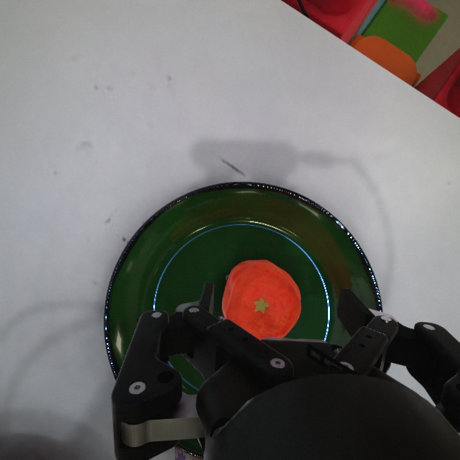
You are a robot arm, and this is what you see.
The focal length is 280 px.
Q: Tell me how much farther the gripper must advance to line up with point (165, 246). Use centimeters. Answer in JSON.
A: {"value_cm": 4.5}
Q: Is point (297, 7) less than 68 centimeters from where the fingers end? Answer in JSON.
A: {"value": true}
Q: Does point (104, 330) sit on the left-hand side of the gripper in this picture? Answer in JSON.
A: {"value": true}
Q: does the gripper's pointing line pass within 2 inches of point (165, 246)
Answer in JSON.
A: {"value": false}
